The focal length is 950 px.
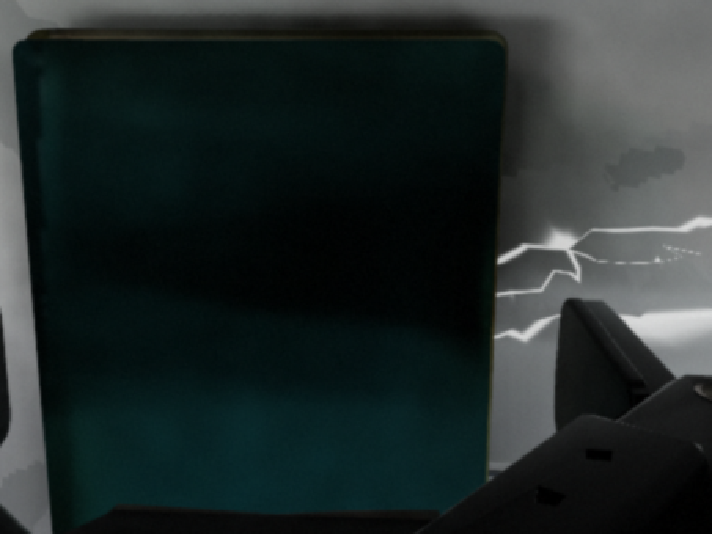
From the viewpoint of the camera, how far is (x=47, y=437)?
0.509ft

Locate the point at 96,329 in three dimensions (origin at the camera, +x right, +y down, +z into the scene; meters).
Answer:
(-0.042, 0.010, 0.151)

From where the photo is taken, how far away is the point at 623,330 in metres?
0.131

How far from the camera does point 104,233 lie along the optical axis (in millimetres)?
147

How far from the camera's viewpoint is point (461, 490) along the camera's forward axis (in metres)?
0.160

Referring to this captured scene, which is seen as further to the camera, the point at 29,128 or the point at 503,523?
the point at 29,128

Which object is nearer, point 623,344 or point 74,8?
point 623,344

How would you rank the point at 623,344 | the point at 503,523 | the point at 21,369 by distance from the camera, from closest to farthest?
the point at 503,523 < the point at 623,344 < the point at 21,369

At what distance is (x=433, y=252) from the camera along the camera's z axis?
15.0 centimetres

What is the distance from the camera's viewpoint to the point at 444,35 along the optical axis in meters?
0.146

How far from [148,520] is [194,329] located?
0.070 meters

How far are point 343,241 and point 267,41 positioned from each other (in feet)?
0.106

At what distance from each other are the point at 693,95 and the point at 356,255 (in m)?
0.065

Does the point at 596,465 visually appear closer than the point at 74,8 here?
Yes

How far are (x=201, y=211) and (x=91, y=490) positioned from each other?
52mm

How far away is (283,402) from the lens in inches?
6.10

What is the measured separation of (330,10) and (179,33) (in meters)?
0.027

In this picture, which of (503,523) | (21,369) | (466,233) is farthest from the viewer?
(21,369)

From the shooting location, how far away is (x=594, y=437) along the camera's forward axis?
0.082 metres

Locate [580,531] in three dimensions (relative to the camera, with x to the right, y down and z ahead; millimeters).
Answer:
(16, 19, 67)

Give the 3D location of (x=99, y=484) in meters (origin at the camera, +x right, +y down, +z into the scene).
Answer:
(-0.043, 0.036, 0.157)

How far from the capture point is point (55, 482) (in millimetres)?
157
